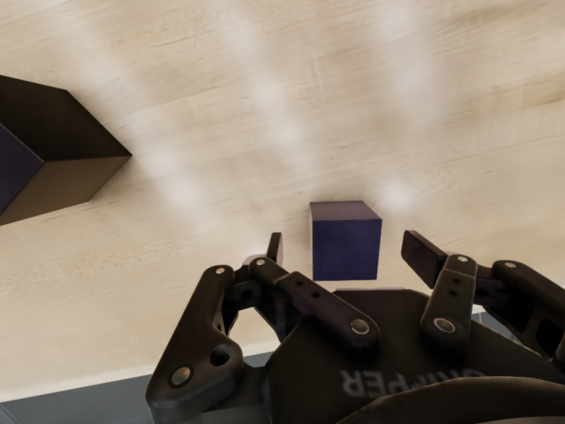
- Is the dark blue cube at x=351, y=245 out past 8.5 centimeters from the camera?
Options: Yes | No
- Yes
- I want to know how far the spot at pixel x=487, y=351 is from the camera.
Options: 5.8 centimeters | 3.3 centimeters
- 5.8 centimeters
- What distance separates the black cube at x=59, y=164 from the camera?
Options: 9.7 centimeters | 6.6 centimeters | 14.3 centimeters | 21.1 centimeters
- 14.3 centimeters
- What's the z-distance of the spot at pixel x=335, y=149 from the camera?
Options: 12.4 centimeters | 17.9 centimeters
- 17.9 centimeters
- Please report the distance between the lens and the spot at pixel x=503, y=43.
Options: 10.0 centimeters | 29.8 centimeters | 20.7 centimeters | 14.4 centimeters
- 14.4 centimeters
